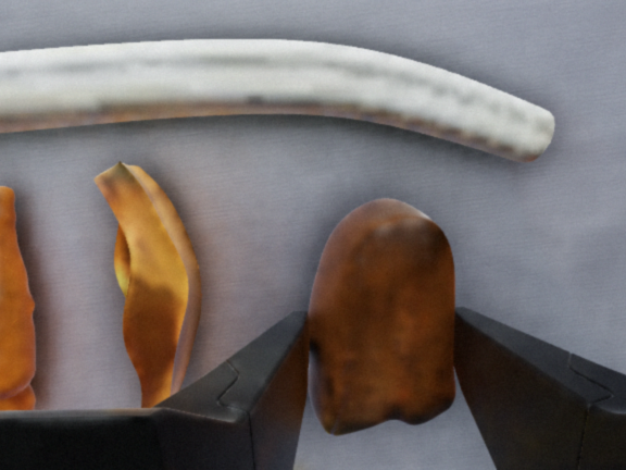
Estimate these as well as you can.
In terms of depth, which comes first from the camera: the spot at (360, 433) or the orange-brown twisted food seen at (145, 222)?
The orange-brown twisted food seen at (145, 222).
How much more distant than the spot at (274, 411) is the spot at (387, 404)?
Approx. 0.027 meters.
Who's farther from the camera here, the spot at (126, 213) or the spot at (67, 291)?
The spot at (67, 291).
